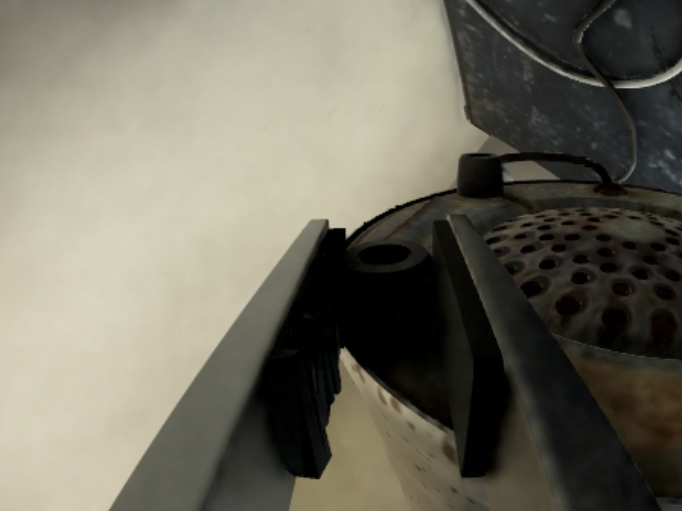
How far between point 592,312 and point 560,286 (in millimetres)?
12

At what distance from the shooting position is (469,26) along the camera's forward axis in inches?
11.04

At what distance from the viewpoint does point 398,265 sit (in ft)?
0.242

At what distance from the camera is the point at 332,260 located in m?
0.065

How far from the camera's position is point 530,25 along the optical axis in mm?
229

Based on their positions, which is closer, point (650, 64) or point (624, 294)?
point (624, 294)

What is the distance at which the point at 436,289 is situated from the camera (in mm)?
77

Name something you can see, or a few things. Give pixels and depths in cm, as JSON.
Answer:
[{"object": "dark power cord", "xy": [547, 155], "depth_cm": 17.2}]

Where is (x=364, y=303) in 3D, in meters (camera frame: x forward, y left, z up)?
(0.074, -0.004, -0.008)

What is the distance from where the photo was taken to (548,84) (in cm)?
27.5

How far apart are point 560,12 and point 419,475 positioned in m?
0.251

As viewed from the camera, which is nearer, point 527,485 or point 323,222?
point 527,485

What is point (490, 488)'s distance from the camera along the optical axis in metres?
0.041

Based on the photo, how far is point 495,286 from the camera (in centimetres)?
5.1

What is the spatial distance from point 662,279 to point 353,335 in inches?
2.93

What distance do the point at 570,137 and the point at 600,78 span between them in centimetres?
11.6

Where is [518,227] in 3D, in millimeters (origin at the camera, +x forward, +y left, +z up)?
(127, -57, 9)

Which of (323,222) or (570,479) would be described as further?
(323,222)
